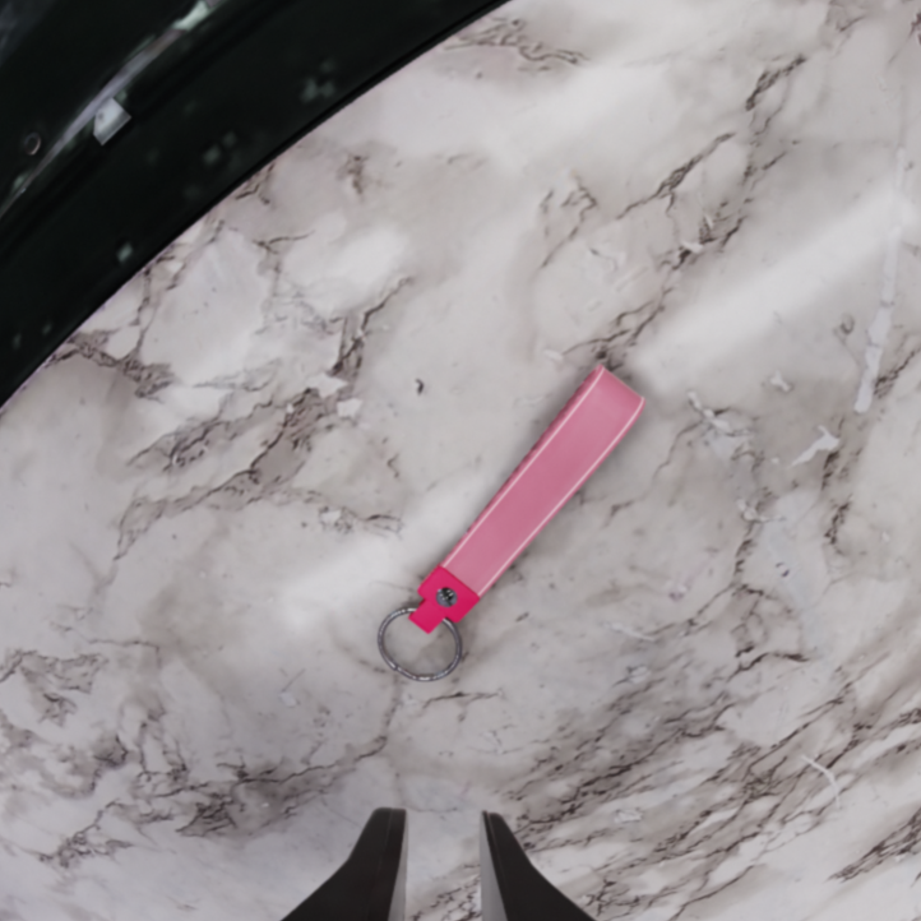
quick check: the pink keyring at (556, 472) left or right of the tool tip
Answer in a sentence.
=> It's right for the pink keyring.
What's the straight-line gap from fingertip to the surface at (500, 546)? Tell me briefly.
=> Around 9.9 centimetres to the surface at (500, 546).
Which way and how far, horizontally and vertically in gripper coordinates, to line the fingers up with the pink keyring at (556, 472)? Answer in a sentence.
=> Move 3.4 centimetres right and 9.9 centimetres up.
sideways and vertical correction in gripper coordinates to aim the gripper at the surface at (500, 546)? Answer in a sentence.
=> The alignment correction needed for the surface at (500, 546) in the end effector's frame is 1.9 centimetres right and 7.6 centimetres up.
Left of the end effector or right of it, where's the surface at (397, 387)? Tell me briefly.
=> Easy: left.
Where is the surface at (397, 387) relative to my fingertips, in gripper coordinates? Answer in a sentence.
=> Shift 1.3 centimetres left, 12.6 centimetres up and 6.2 centimetres forward.
